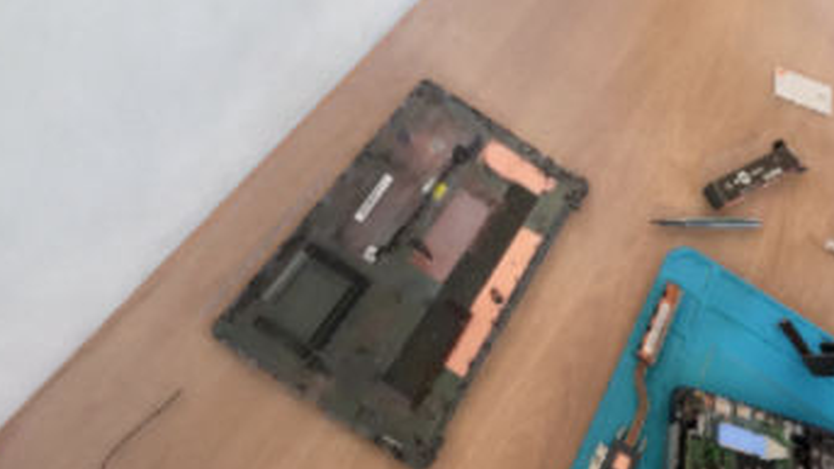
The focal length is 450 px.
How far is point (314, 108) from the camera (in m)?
0.51
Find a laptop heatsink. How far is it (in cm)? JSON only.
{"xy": [623, 453], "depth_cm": 44.1}
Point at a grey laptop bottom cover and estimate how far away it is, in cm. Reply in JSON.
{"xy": [407, 331], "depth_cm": 44.6}
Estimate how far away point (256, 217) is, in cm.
46.1
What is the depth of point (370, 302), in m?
0.45
